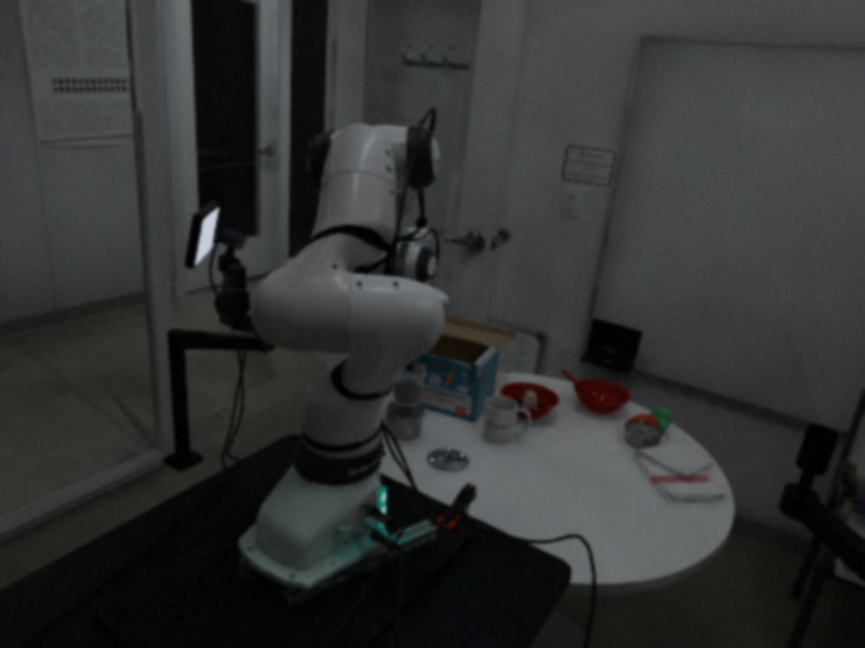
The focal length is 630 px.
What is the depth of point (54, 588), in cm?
84.3
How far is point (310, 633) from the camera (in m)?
0.796
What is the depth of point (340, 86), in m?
2.807
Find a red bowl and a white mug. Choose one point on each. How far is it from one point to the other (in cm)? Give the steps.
Red bowl: at (607, 390), depth ≈ 184.8 cm
White mug: at (494, 422), depth ≈ 154.7 cm
Offset in the image plane ≈ 36.7 cm
Depth offset = 184.8 - 154.7 = 30.1 cm
Total distance = sqrt(offset in the image plane^2 + depth offset^2) = sqrt(36.7^2 + 30.1^2) = 47.5 cm
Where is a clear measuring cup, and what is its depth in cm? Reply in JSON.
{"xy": [409, 385], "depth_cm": 148.7}
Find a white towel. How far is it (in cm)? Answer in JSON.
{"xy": [685, 464], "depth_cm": 151.2}
